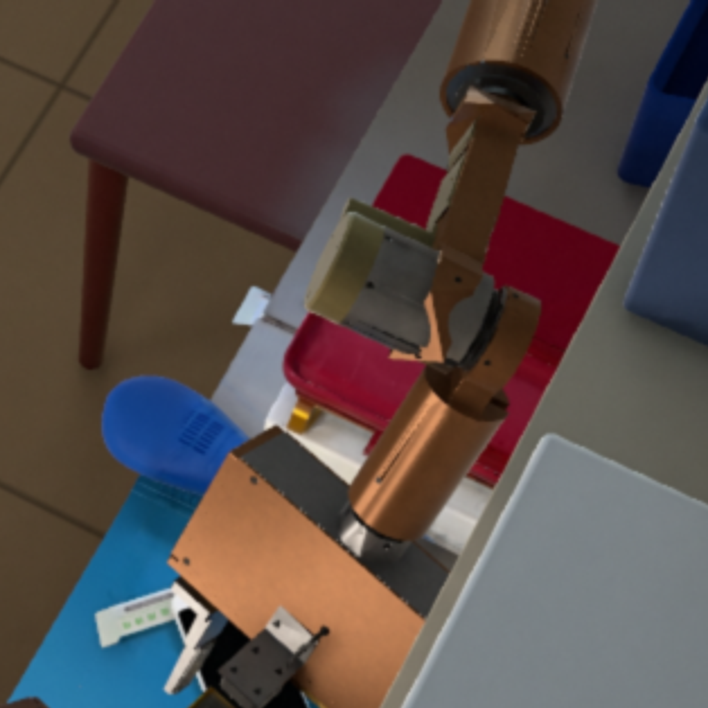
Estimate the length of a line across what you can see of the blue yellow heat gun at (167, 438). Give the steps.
Real size ≈ 6.4 cm
Opposite edges: (148, 477), (192, 390)
Size in pixels = √((192 − 148)² + (477 − 390)²) = 97 px
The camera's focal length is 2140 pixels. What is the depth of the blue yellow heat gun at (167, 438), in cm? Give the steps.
Depth = focal length × real size ÷ size in pixels = 2140 × 6.4 ÷ 97 = 141.2 cm
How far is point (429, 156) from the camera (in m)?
1.46
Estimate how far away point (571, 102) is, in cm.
146.6
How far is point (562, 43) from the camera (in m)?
1.01
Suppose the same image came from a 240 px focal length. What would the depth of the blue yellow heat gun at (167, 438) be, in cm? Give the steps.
Depth = focal length × real size ÷ size in pixels = 240 × 6.4 ÷ 97 = 15.8 cm
